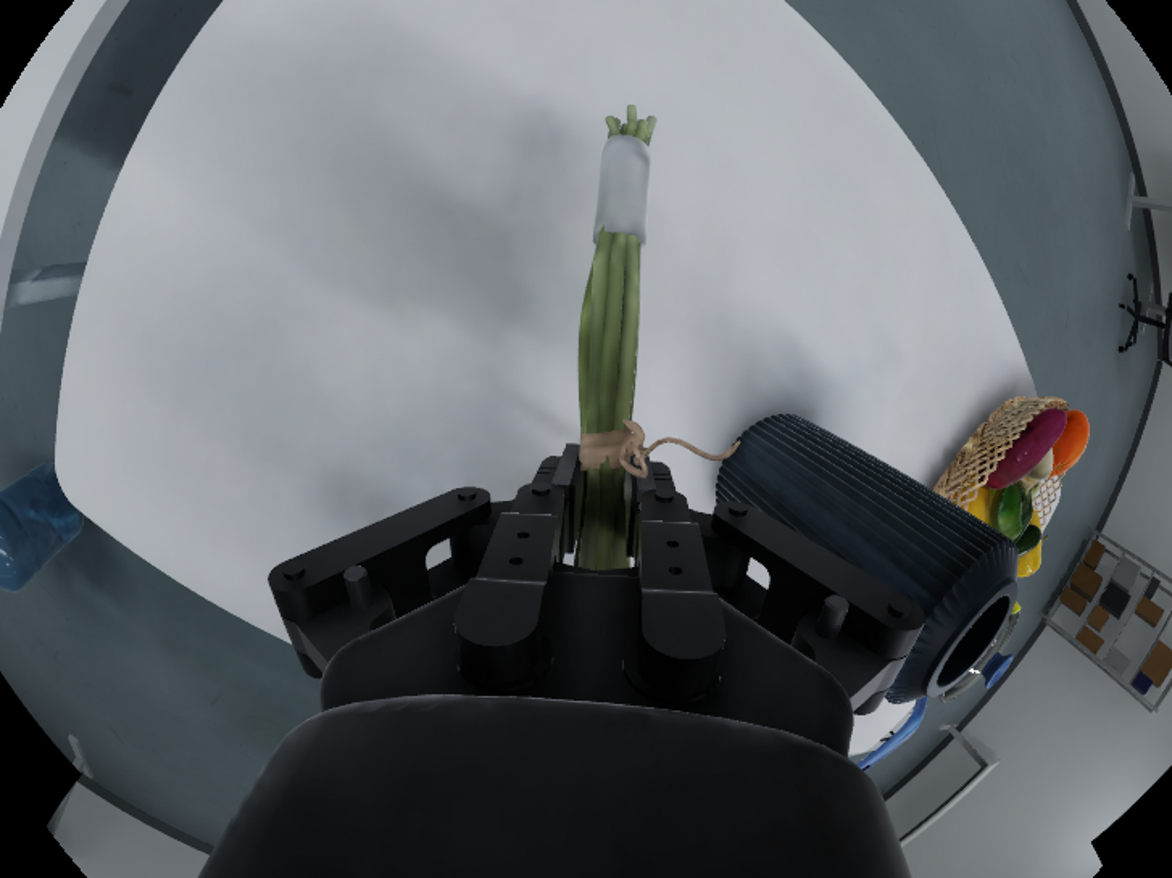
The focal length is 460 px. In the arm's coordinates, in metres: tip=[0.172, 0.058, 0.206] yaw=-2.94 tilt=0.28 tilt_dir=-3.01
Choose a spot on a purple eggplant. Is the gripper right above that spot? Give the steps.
Purple eggplant: pixel (1034, 434)
Spot straight below the gripper: (553, 391)
Gap right in the picture ≈ 0.442 m
Gap up in the picture ≈ -0.020 m
Picture right, in the arm's axes = (cos(yaw), sin(yaw)) = (cos(-2.94), sin(-2.94)) = (-0.980, -0.200)
Picture up, in the arm's axes = (-sin(yaw), cos(yaw)) = (0.200, -0.980)
Move = gap right × picture right + gap up × picture up = 0.442 × (-0.980, -0.200) + (-0.020) × (0.200, -0.980) = (-0.437, -0.069) m
Goal = tip + move = (0.172, 0.058) + (-0.437, -0.069) = (-0.265, -0.011) m
Length of the move = √((-0.437)² + (-0.069)²) = 0.442 m
Lined up (within 0.02 m)? 0.442 ≥ 0.02, so no
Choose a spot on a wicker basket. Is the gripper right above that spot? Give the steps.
Wicker basket: pixel (974, 450)
Spot straight below the gripper: (553, 391)
Gap right in the picture ≈ 0.400 m
Gap up in the picture ≈ -0.050 m
Picture right, in the arm's axes = (cos(yaw), sin(yaw)) = (cos(-2.94), sin(-2.94)) = (-0.980, -0.200)
Picture up, in the arm's axes = (-sin(yaw), cos(yaw)) = (0.200, -0.980)
Move = gap right × picture right + gap up × picture up = 0.400 × (-0.980, -0.200) + (-0.050) × (0.200, -0.980) = (-0.402, -0.031) m
Goal = tip + move = (0.172, 0.058) + (-0.402, -0.031) = (-0.230, 0.027) m
Length of the move = √((-0.402)² + (-0.031)²) = 0.403 m
Lined up (within 0.02 m)? 0.403 ≥ 0.02, so no
